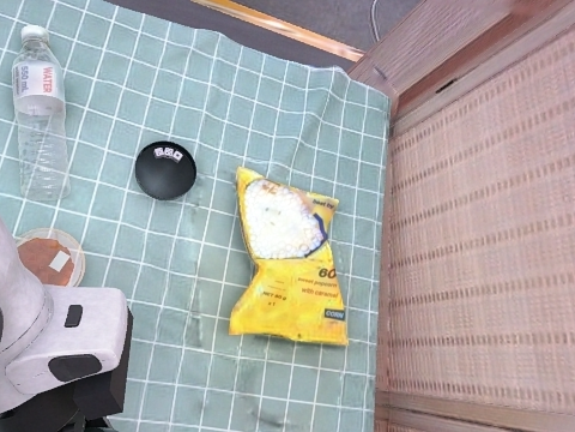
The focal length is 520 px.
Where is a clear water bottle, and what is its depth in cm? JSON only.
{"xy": [38, 150], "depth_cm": 61.0}
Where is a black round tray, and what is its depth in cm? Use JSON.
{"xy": [163, 181], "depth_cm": 70.9}
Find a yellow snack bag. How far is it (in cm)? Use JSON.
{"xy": [300, 220], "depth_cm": 72.6}
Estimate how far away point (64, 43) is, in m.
0.71
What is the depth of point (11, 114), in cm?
66.5
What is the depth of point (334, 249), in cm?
78.0
